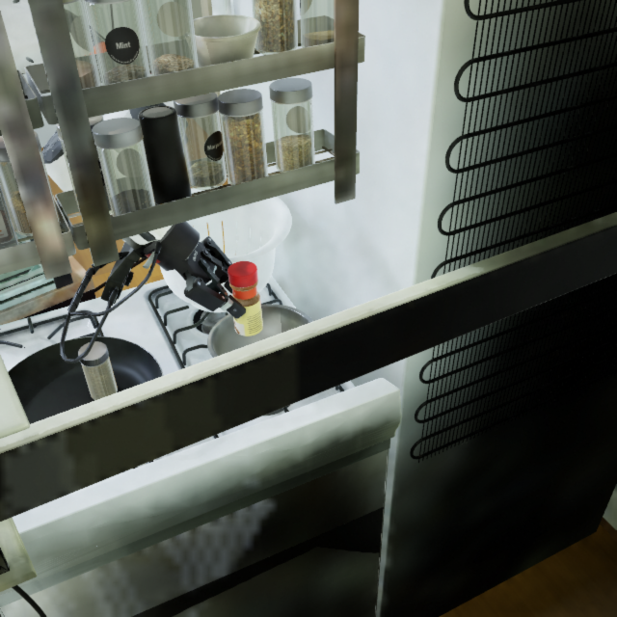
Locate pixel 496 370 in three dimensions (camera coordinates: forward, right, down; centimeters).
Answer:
(126.3, 33.4, 11.0)

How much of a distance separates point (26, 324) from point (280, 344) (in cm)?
69.2

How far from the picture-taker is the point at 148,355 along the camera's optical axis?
1.169 metres

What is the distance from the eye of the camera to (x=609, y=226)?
1049 millimetres

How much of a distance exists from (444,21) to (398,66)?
0.348 feet

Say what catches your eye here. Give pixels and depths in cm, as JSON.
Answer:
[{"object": "spice jar", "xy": [121, 194], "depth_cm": 67.2}, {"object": "stove", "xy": [151, 293], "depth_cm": 141.0}, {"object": "seasoning jar", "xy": [253, 323], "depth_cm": 109.4}]

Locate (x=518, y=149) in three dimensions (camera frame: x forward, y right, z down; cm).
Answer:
(96.3, 28.3, -21.4)

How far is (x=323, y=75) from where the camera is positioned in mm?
1080

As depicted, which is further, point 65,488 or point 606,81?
point 606,81

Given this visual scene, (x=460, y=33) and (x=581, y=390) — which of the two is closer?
(x=460, y=33)

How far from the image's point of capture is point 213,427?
87.5cm

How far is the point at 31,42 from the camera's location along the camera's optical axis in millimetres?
1003

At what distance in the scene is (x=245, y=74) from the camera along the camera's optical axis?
656 millimetres

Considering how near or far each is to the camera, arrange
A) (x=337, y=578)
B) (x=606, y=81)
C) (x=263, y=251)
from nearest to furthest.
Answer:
(x=606, y=81) < (x=263, y=251) < (x=337, y=578)

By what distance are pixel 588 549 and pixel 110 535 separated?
150.8 centimetres

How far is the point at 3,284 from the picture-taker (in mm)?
1505

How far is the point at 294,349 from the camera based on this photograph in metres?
0.868

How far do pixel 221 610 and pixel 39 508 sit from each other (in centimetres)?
43.6
